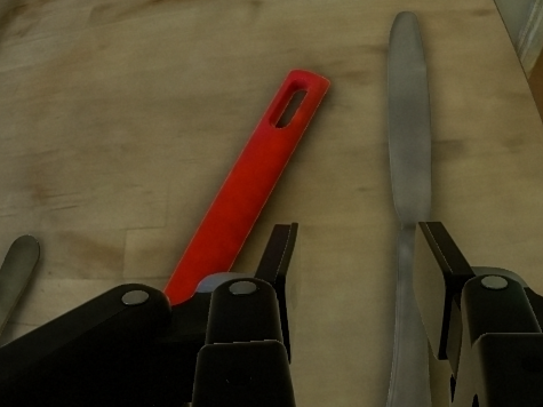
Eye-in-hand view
The distance from the camera to the table knife at pixel (407, 77) comes out to 0.204 m.
In camera coordinates, the red spatula at pixel (218, 222) has a depth of 0.183 m.
Measured from the camera, the point at (157, 242) is 0.196 m away.
The range from the camera to the point at (449, 268) is 0.087 m.
Along the optical axis, the point at (62, 166) is offset behind the point at (397, 207) by 0.041 m.
A straight line from the table knife at pixel (407, 77) to the red spatula at pixel (218, 222) would be 0.114 m long.
Relative to the camera, the point at (320, 207) sits at a depth of 0.190 m.
